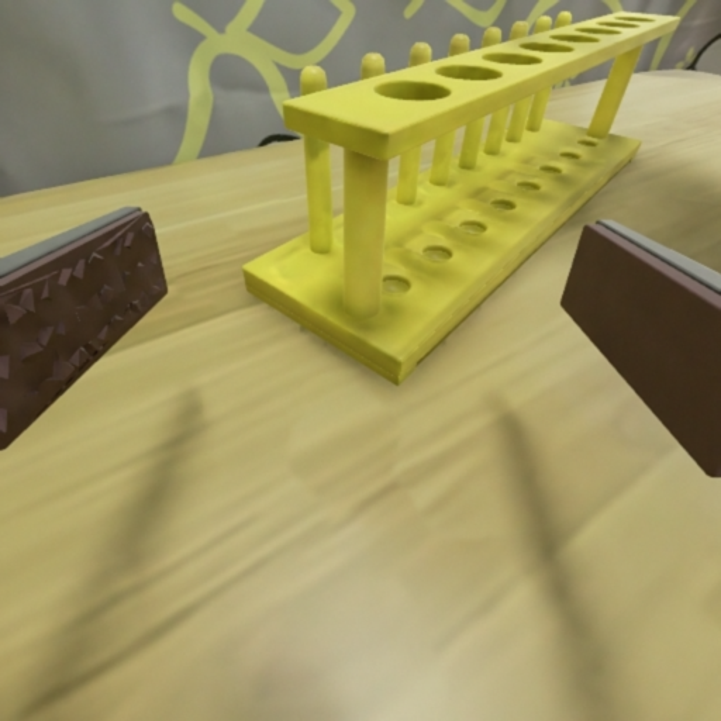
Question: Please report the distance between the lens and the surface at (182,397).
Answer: Roughly 13.9 cm.

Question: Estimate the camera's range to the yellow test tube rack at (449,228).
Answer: 19.6 cm from the camera.

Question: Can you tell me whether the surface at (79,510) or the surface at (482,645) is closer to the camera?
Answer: The surface at (482,645).

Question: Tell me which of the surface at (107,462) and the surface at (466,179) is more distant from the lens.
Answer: I think the surface at (466,179).

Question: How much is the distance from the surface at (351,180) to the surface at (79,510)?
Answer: Close to 11.7 cm.

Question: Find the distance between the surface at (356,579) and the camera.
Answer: It's 10.0 cm away.

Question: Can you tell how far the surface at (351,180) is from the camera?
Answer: I'd say 11.5 cm.

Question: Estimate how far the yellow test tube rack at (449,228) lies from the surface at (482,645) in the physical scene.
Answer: Just about 16.4 cm.

